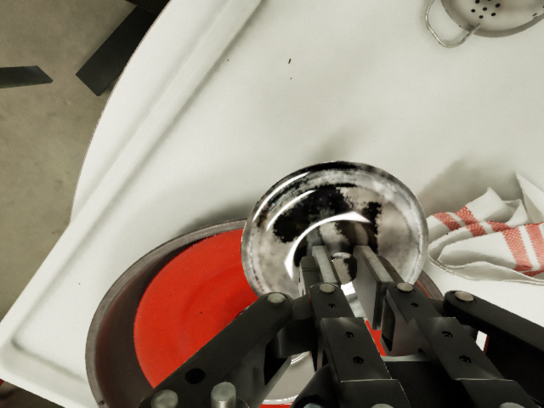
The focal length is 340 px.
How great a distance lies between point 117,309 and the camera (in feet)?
0.929

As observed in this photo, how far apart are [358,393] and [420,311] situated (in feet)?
0.162

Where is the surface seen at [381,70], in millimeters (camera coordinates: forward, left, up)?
(244, -80, 97)

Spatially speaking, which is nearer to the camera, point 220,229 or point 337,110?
point 220,229

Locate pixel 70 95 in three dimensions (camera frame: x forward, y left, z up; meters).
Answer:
(0.929, 0.550, 0.297)

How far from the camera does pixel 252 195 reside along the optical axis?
0.922 ft

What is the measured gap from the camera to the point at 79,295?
31.8 cm

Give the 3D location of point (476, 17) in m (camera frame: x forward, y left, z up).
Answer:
(0.223, -0.136, 0.124)

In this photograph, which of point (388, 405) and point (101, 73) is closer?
point (388, 405)

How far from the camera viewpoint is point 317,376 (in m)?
0.085

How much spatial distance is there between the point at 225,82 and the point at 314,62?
65 millimetres

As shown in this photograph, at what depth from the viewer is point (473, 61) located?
242 mm

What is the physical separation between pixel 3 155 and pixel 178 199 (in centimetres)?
100.9

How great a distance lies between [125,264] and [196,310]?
3.04 inches

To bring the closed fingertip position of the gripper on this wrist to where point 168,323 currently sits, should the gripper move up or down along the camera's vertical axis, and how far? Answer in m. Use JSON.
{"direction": "down", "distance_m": 0.079}

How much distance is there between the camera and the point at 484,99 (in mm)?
253

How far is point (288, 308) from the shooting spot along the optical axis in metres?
0.111

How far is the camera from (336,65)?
0.794ft

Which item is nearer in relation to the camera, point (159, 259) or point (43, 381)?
point (159, 259)

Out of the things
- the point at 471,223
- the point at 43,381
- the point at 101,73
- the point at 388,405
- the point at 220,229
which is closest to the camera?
the point at 388,405

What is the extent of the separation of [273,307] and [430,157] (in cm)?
21.6

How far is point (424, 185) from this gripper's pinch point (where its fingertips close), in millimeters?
155

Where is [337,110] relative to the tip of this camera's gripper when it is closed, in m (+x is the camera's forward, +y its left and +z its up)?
(0.088, -0.017, 0.101)

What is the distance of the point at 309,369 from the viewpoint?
1.063ft

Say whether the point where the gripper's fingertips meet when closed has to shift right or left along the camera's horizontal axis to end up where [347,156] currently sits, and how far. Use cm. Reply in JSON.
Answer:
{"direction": "right", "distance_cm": 2.8}

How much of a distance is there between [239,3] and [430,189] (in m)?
0.203

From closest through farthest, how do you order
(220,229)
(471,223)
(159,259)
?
(220,229), (471,223), (159,259)
